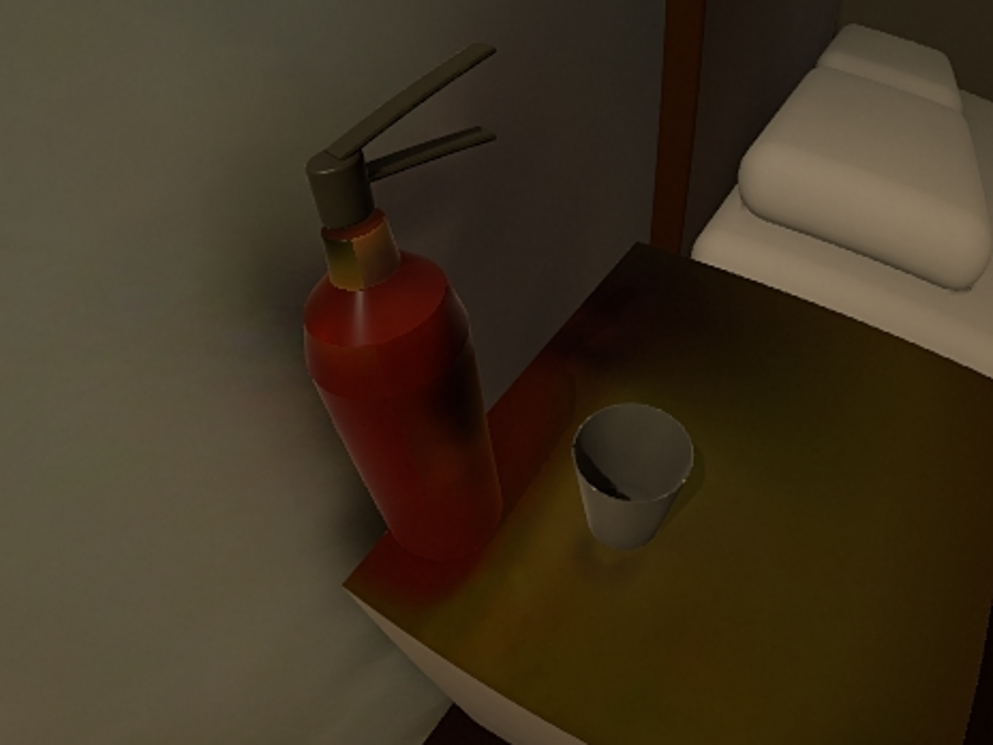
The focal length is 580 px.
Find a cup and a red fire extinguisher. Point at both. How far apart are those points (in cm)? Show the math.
Cup: pixel (621, 508), depth: about 31.0 cm
Red fire extinguisher: pixel (369, 320), depth: about 22.6 cm
Offset across the image: about 14.7 cm
Depth offset = 31.0 - 22.6 = 8.4 cm
Straight-line distance = sqrt(offset across the image^2 + depth offset^2) = sqrt(14.7^2 + 8.4^2) = 16.9 cm
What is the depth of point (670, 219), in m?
0.739
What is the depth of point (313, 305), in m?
0.236
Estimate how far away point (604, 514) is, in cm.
32.7
